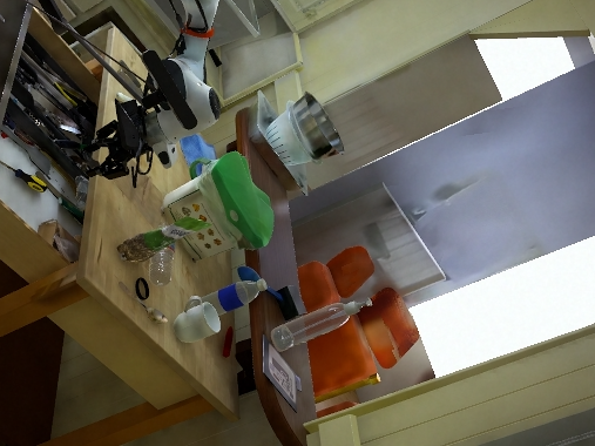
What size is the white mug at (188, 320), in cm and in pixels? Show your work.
Actual span ~ 11.6 cm
Edge pixels: (173, 327), (215, 310)
Span in pixels = sqrt((215 - 173)**2 + (327 - 310)**2) = 45 px
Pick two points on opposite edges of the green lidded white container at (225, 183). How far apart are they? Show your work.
Actual span ~ 28.5 cm
Edge pixels: (191, 163), (241, 249)
Span in pixels = sqrt((241 - 191)**2 + (249 - 163)**2) = 99 px
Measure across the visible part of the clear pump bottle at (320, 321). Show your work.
Actual span ~ 27.8 cm
Edge pixels: (272, 342), (370, 301)
Span in pixels = sqrt((370 - 272)**2 + (342 - 301)**2) = 106 px
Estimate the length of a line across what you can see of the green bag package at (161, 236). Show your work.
Actual span ~ 21.0 cm
Edge pixels: (120, 257), (197, 219)
Span in pixels = sqrt((197 - 120)**2 + (257 - 219)**2) = 86 px
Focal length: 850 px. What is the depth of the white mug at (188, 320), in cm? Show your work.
Distance from the camera = focal length * actual span / span in pixels = 850 * 11.6 / 45 = 219.1 cm
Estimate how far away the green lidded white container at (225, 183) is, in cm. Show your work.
Distance from the camera = focal length * actual span / span in pixels = 850 * 28.5 / 99 = 244.7 cm
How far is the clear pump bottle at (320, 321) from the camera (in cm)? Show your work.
Distance from the camera = focal length * actual span / span in pixels = 850 * 27.8 / 106 = 222.9 cm
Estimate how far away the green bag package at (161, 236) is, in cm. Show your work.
Distance from the camera = focal length * actual span / span in pixels = 850 * 21.0 / 86 = 207.6 cm
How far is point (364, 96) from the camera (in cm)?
293.8
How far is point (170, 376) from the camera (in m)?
2.18
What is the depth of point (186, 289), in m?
2.27
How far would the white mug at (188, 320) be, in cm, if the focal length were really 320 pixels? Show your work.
Distance from the camera = focal length * actual span / span in pixels = 320 * 11.6 / 45 = 82.5 cm
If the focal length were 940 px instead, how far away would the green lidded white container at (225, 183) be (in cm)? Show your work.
Distance from the camera = focal length * actual span / span in pixels = 940 * 28.5 / 99 = 270.6 cm
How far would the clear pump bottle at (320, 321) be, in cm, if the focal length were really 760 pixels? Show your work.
Distance from the camera = focal length * actual span / span in pixels = 760 * 27.8 / 106 = 199.3 cm
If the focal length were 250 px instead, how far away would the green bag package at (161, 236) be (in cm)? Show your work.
Distance from the camera = focal length * actual span / span in pixels = 250 * 21.0 / 86 = 61.0 cm
